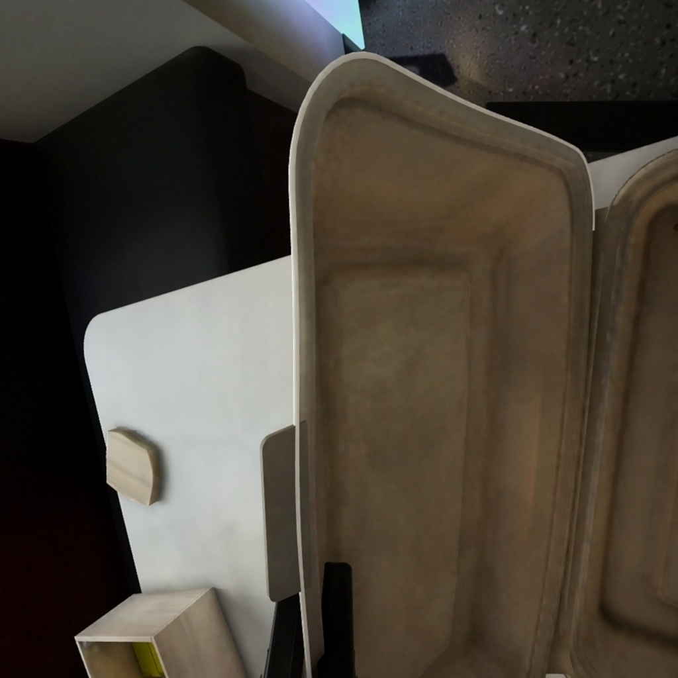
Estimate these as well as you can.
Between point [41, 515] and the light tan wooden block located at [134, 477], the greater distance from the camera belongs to point [41, 515].
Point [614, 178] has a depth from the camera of 21 cm.
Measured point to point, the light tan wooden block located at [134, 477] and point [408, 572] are 35 cm apart.
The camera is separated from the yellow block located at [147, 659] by 44 cm.
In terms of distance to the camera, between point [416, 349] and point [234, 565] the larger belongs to point [234, 565].
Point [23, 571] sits 80 cm from the camera.
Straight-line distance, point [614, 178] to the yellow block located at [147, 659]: 55 cm.
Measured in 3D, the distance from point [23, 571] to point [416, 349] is 98 cm.
